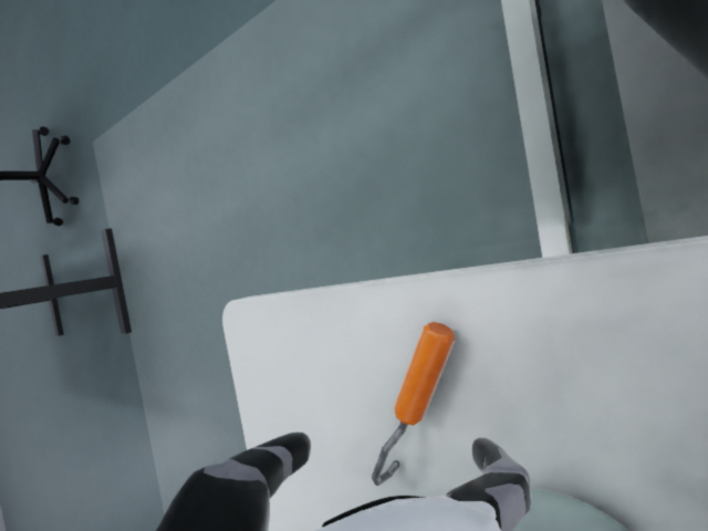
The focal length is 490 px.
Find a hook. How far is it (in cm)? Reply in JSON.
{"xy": [413, 391], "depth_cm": 35.3}
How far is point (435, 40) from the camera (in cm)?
126.9
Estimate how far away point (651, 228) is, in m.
0.95
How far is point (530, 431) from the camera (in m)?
0.32
